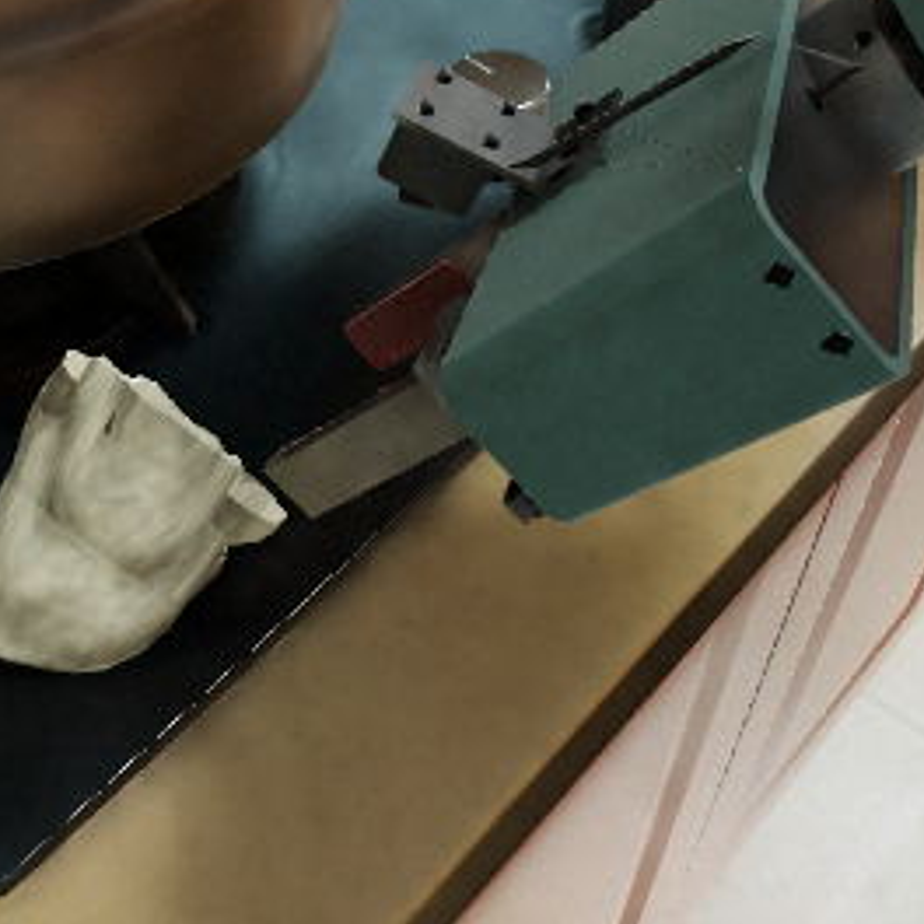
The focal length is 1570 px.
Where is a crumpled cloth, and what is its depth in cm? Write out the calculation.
Location: (124, 460)
Edge pixels: (12, 465), (176, 615)
Size in the image = √((176 − 12)² + (615 − 465)²) = 222 px
Actual size ≈ 6.3 cm
Depth = focal length × actual size ÷ size in the image = 1570 × 6.3 ÷ 222 = 44.6 cm
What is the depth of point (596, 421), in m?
0.291
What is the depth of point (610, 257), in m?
0.280
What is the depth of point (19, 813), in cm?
41.7
